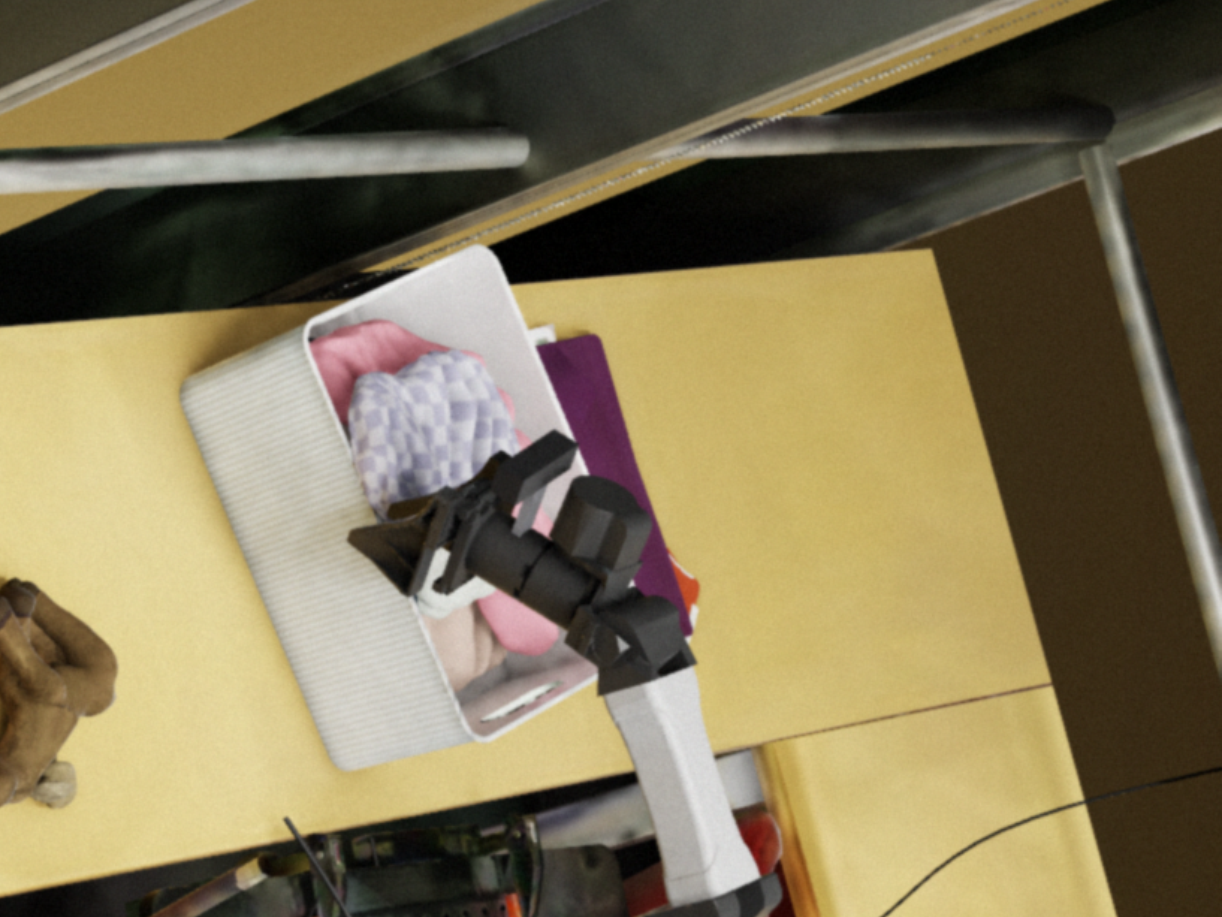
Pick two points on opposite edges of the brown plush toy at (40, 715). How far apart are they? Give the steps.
Real size ≈ 16.9 cm
Endpoints: (35, 799), (49, 598)
Apparent size = √((49 - 35)² + (799 - 598)²) = 201 px
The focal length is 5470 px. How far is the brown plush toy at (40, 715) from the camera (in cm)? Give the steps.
Depth = focal length · real size / apparent size = 5470 · 16.9 / 201 = 459.9 cm
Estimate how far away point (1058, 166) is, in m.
5.589
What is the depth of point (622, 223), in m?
5.949
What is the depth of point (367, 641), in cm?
458.9
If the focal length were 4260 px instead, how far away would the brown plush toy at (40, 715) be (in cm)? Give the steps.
Depth = focal length · real size / apparent size = 4260 · 16.9 / 201 = 358.2 cm
